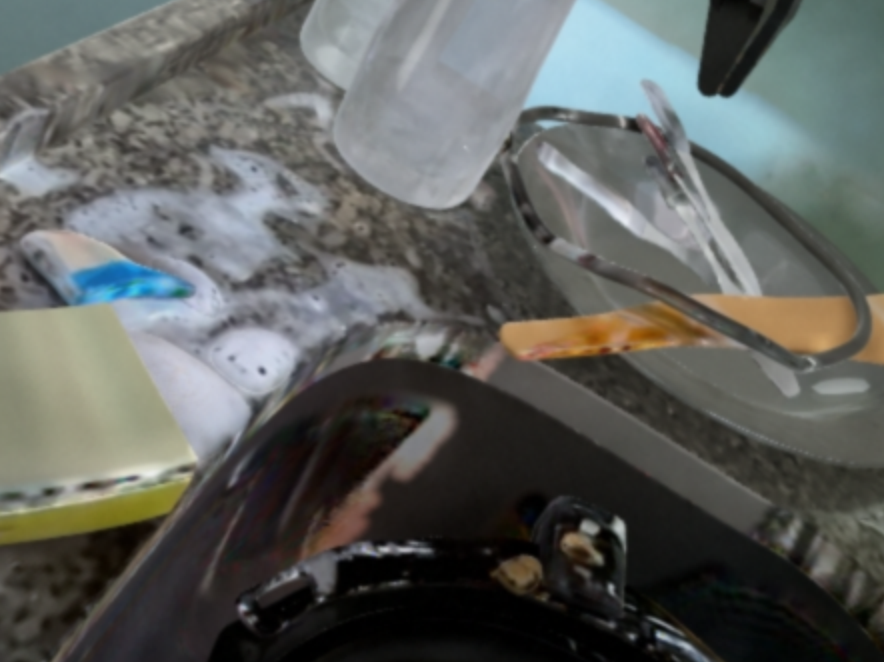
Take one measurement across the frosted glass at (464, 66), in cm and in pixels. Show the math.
Physical span: about 7.0 cm
Edges: (378, 23), (527, 97)
Span in the image = sqrt((527 - 378)^2 + (97 - 23)^2) = 166 px
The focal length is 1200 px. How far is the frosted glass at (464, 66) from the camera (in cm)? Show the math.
Distance = focal length * physical span / span in the image = 1200 * 7.0 / 166 = 50.6 cm
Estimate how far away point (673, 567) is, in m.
0.521
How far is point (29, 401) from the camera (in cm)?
30.3
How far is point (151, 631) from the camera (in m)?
0.433
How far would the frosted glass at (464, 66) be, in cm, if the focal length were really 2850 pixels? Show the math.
Distance = focal length * physical span / span in the image = 2850 * 7.0 / 166 = 120.2 cm
